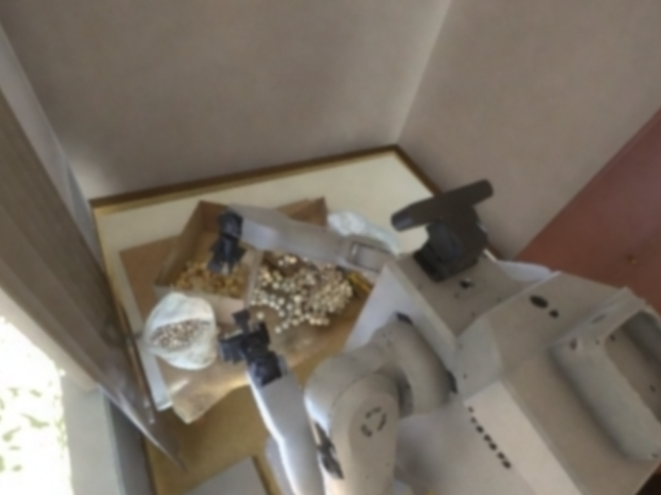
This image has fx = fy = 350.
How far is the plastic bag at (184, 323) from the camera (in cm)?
104.5
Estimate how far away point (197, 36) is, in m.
1.842
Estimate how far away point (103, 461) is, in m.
1.137
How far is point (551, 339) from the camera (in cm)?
41.0
